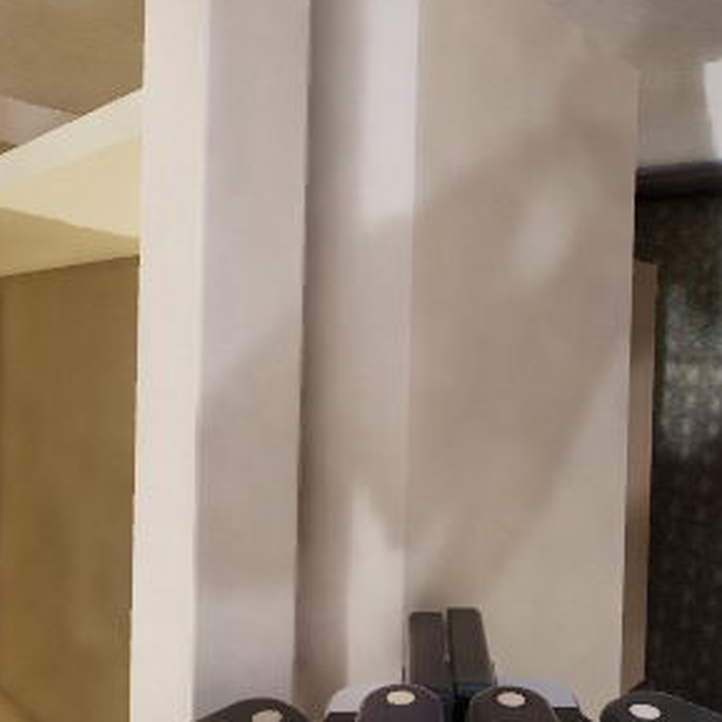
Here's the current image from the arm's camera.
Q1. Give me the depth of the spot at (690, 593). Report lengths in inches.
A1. Roughly 27.5 in.

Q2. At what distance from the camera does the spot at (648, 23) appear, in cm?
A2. Roughly 35.2 cm.

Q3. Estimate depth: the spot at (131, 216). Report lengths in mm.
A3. Roughly 289 mm.

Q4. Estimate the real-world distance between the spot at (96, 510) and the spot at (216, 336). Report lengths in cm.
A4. Roughly 36.4 cm.

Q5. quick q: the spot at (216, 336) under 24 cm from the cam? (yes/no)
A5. Yes.

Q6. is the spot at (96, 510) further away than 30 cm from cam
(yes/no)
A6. Yes.

